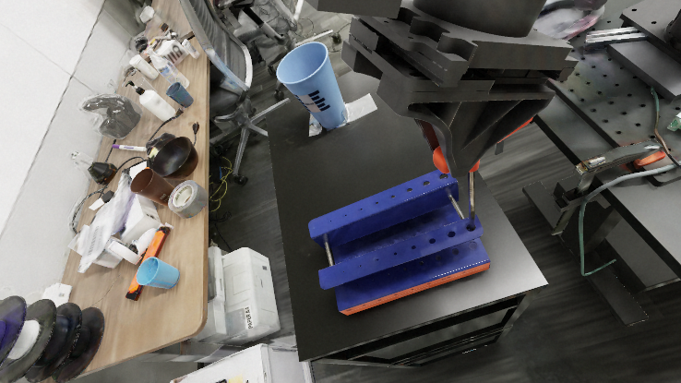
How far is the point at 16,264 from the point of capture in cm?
100.0

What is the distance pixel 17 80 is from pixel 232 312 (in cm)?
129.2

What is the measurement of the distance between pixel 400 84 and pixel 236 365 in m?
1.190

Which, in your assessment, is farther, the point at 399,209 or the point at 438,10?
the point at 399,209

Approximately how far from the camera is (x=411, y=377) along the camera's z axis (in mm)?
1182

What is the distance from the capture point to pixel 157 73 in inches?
62.16

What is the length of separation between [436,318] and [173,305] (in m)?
0.760

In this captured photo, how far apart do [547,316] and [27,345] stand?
1574 mm

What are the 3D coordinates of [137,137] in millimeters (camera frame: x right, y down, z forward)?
(-893, -236, 1356)

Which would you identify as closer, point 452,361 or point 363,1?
point 363,1

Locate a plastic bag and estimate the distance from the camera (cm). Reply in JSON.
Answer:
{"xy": [113, 216], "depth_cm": 100.0}

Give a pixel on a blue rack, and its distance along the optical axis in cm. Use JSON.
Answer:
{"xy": [390, 251], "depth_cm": 34.9}

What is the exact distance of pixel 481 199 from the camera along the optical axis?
16.65 inches

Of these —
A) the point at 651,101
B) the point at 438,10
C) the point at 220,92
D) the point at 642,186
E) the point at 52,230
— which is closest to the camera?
the point at 438,10

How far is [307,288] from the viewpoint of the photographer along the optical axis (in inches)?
17.81

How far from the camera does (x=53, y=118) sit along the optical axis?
1321mm

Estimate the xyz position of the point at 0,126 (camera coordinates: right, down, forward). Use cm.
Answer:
(-124.2, -23.6, 111.6)

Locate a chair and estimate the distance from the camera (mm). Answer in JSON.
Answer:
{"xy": [225, 73], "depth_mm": 1448}

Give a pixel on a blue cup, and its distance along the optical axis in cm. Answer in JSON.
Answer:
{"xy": [301, 77], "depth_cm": 55.1}

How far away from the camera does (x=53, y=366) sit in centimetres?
79.4

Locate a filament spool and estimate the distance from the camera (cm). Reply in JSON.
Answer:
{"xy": [62, 344], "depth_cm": 81.3}

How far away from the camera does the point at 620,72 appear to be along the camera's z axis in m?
0.494
